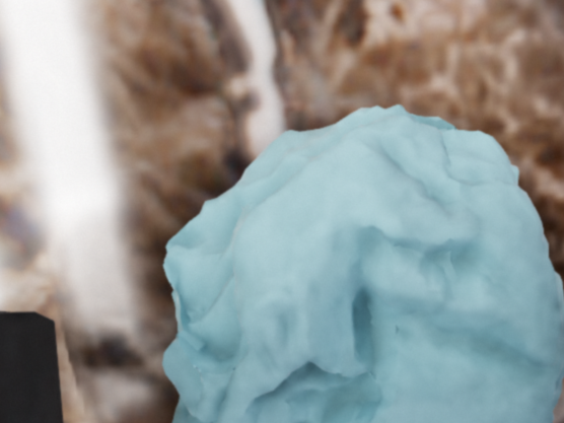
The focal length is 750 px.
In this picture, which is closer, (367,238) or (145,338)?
(367,238)

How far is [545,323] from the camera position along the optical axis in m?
0.072

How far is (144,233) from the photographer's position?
96mm

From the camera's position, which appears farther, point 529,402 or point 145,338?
point 145,338

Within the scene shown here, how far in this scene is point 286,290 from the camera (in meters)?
0.069

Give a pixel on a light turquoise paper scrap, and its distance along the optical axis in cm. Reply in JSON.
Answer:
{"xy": [379, 370], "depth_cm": 7.8}

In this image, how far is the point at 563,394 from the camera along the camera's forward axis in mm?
98

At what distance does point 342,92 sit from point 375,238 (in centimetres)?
2.5

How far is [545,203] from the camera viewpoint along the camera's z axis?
92mm

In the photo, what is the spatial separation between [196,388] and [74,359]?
2.9 centimetres

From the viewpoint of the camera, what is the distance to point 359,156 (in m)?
0.073

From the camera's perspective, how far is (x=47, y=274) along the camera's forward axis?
9.8 centimetres

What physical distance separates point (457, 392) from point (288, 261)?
0.023 metres

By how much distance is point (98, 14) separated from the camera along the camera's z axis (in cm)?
9.0

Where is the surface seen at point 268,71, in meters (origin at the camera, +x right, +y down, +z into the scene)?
(-0.002, -0.017, 0.090)

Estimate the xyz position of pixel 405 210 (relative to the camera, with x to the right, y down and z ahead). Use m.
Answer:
(0.011, 0.000, 0.069)
